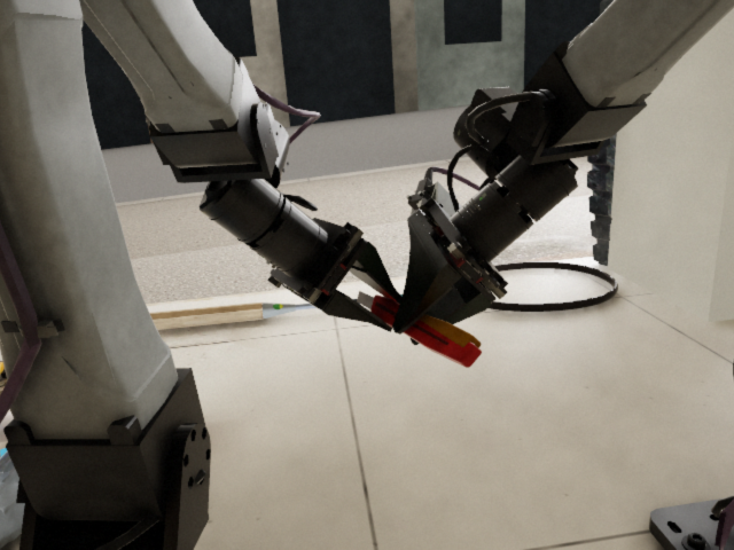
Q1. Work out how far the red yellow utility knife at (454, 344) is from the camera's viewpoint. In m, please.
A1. 0.455 metres

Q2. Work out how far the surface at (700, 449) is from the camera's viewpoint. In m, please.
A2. 0.444 metres

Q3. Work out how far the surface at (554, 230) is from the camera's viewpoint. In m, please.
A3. 2.096 metres

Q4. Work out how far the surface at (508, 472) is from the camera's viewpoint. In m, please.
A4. 0.434 metres

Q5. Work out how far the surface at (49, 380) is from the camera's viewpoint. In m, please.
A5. 0.244 metres

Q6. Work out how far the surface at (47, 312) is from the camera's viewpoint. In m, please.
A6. 0.230 metres

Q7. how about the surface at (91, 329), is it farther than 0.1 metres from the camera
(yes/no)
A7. Yes

